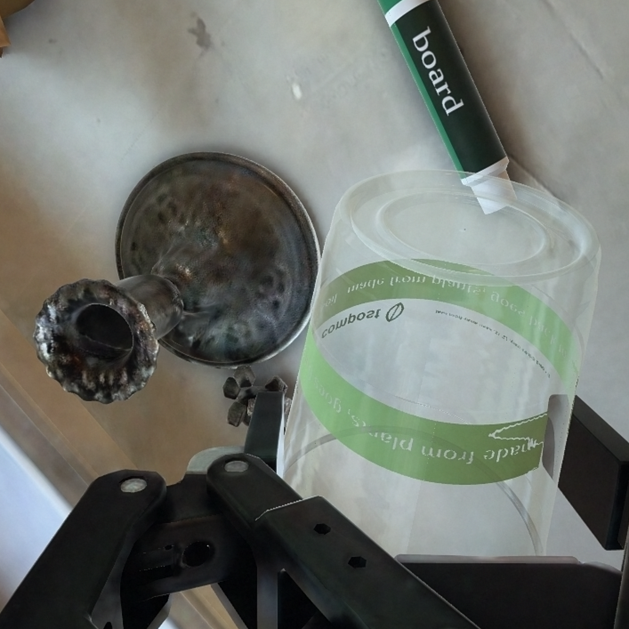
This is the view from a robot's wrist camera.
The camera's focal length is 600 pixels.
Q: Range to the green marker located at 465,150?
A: Roughly 20.2cm.
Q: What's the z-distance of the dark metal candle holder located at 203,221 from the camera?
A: Roughly 24.2cm.
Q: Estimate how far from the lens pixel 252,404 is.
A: Roughly 25.4cm.
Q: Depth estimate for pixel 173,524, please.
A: Roughly 10.9cm.
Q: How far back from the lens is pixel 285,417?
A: Roughly 27.7cm.
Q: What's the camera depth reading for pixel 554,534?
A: Roughly 25.7cm.
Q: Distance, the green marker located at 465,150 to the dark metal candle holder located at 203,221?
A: Roughly 10.5cm.
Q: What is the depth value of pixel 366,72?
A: Roughly 21.9cm.
